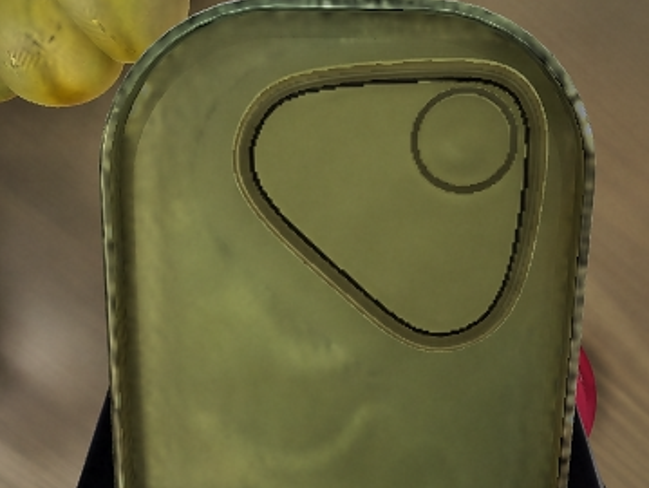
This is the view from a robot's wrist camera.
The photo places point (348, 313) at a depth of 9.9 cm.
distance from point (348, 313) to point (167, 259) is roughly 2.3 cm
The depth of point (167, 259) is 9.8 cm.
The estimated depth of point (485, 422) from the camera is 10.2 cm.
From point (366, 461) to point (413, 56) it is 5.1 cm.
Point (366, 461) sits 10.4 cm from the camera.
